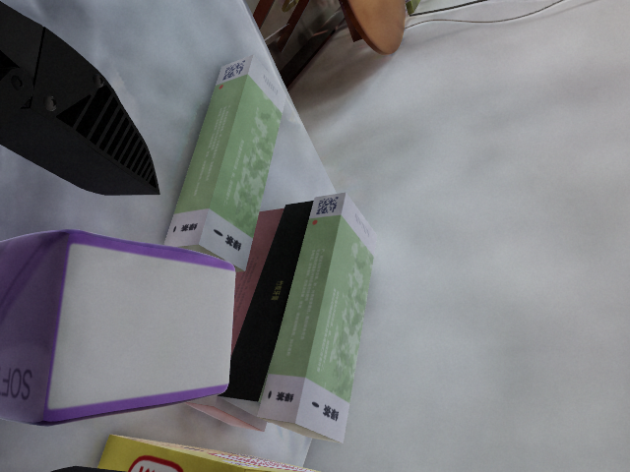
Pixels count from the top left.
In the depth comparison of the purple tissue box at <169, 316> and the green box at <295, 404>, the closer one is the purple tissue box.
A ruler laid along the green box at <295, 404> would read about 18.7 cm.
